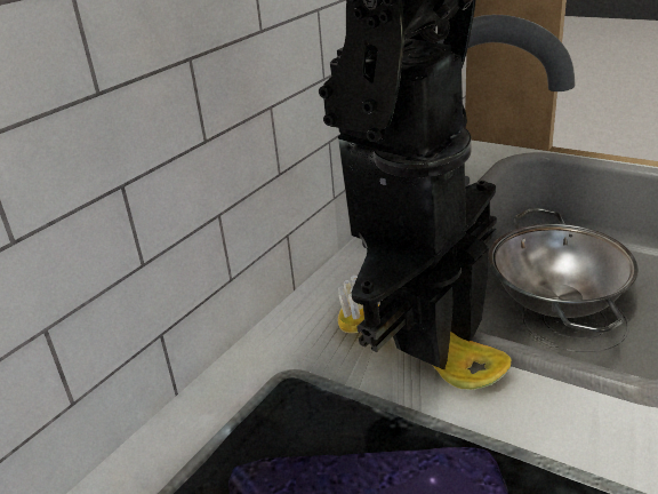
pixel [395, 441] depth value: 27.9 centimetres
the yellow utensil located at [457, 350] depth (from camera): 32.2 centimetres
pixel [51, 240] distance to camera: 24.4 centimetres
measured depth of pixel [295, 214]: 37.4 centimetres
